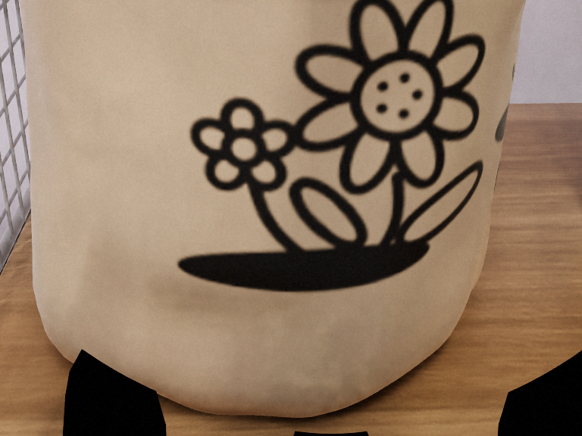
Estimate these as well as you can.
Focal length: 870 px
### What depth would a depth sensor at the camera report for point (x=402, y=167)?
0.155 m

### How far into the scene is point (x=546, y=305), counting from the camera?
0.211 m

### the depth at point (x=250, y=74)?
0.142 m

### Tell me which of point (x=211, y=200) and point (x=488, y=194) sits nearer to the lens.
Point (x=211, y=200)

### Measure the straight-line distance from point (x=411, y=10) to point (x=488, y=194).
0.054 m

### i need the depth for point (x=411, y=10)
0.142 m

